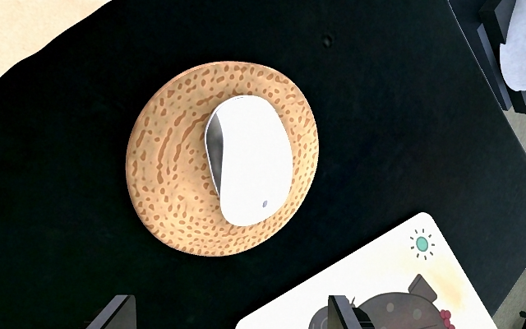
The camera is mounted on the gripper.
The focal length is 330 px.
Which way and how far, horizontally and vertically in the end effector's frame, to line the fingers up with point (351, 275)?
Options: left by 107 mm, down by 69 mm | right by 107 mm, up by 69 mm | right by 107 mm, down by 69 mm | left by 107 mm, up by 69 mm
right by 107 mm, down by 69 mm
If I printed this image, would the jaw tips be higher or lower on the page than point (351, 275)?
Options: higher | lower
lower
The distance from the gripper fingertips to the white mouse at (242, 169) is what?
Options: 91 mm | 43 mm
91 mm
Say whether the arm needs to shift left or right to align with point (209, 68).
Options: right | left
left
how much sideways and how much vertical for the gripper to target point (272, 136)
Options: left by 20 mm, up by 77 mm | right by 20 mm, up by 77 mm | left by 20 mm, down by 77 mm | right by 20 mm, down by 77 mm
right by 20 mm, up by 77 mm
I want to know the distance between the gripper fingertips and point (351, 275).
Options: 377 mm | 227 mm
227 mm
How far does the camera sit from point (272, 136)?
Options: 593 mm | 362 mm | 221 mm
221 mm
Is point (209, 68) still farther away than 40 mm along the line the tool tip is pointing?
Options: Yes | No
Yes
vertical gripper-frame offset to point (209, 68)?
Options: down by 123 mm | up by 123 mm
up by 123 mm
